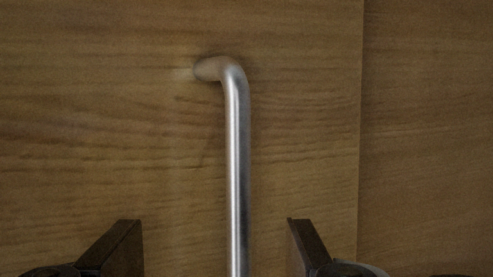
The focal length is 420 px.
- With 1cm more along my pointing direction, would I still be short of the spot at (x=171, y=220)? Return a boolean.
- True
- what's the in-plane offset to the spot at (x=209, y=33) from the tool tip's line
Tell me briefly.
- Needs 0.4cm left and 6.8cm up to point at the spot at (x=209, y=33).
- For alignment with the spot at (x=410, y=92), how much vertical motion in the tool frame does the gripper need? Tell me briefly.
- Go 4.7cm up.
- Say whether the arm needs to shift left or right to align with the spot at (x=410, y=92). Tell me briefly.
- From what I can see, right.
